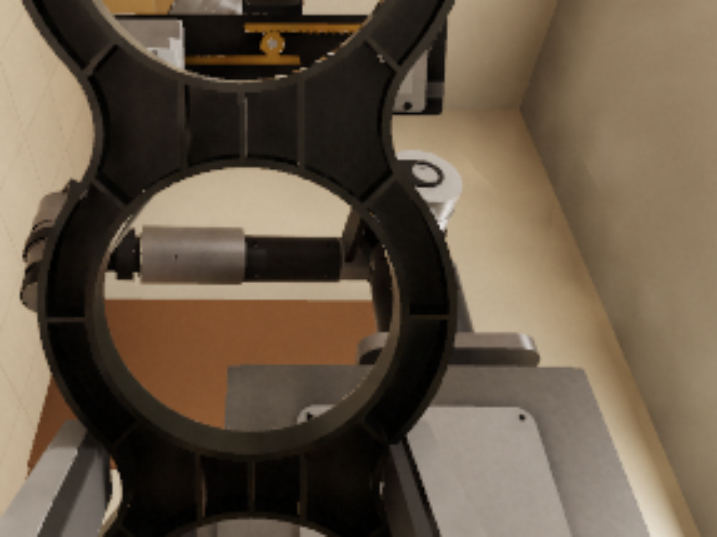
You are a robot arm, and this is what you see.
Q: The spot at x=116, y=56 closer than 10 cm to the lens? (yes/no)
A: Yes.
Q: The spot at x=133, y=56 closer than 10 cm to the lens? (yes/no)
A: Yes.
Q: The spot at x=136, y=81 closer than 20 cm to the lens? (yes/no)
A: Yes.
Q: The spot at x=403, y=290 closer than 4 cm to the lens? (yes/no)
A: No.
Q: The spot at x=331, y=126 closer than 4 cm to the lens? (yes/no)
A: No.
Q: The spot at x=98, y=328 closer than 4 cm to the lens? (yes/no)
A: No.
